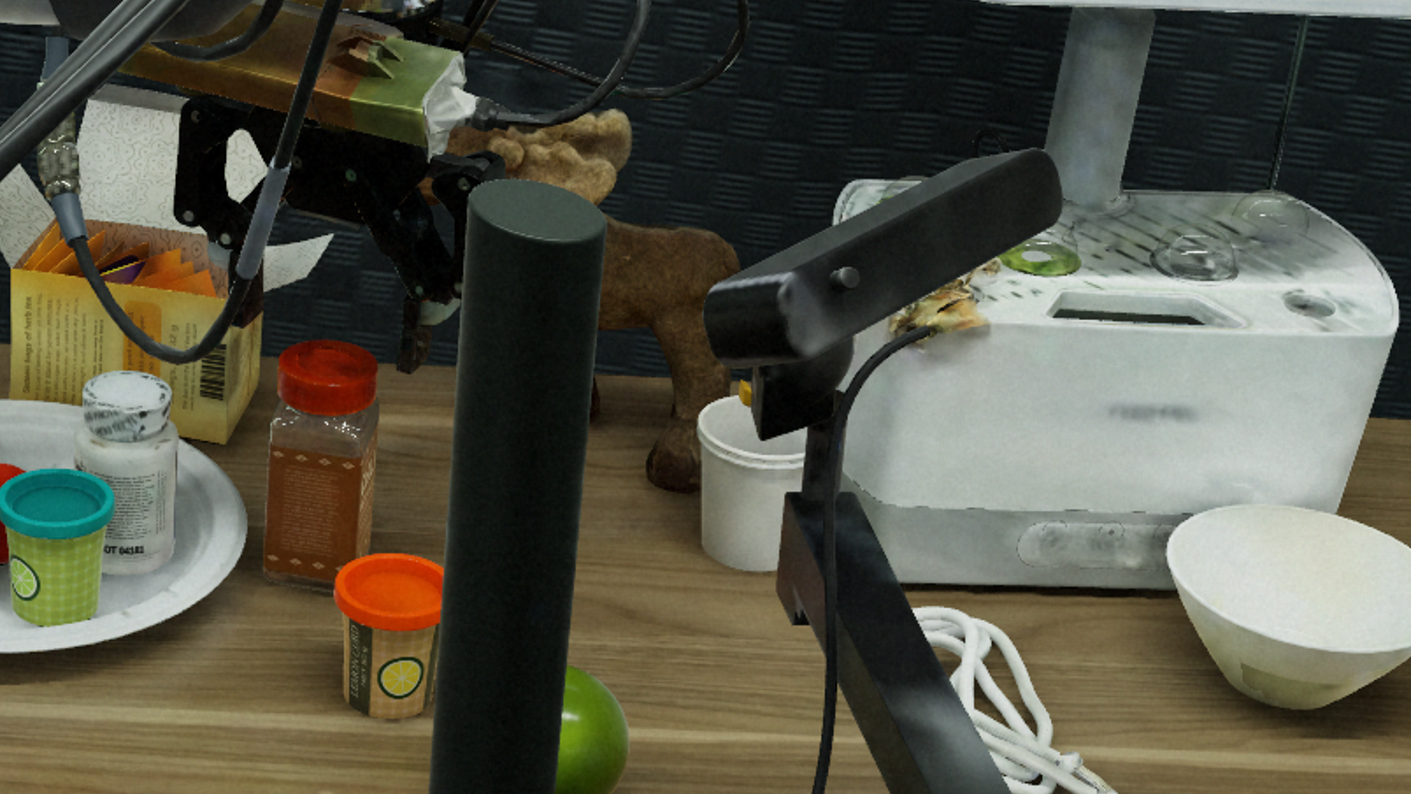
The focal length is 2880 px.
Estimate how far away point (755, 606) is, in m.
1.32
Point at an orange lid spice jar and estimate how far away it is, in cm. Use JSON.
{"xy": [330, 489], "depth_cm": 127.5}
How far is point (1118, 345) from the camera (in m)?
1.28
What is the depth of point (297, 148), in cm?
121.0
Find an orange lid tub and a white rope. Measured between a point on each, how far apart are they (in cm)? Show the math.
Orange lid tub: at (372, 654), depth: about 120.0 cm
White rope: at (976, 631), depth: about 126.8 cm
Difference across the image: about 26.2 cm
Depth difference = 126.8 - 120.0 = 6.8 cm
Straight-line distance = sqrt(difference across the image^2 + depth difference^2) = sqrt(26.2^2 + 6.8^2) = 27.1 cm
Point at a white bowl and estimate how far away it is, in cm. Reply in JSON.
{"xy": [1255, 566], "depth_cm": 133.1}
